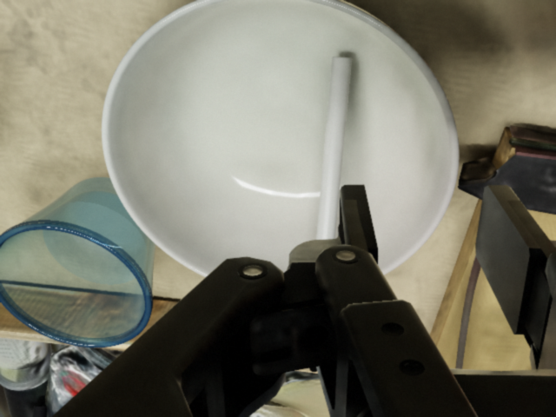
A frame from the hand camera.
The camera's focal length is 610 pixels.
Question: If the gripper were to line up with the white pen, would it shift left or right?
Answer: Left

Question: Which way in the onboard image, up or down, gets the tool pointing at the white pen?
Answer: Up

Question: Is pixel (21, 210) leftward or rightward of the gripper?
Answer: Left

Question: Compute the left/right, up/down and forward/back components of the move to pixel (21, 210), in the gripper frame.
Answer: Left by 7.6 in / down by 3.0 in / forward by 6.1 in

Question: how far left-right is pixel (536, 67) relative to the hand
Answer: Right by 2.6 in

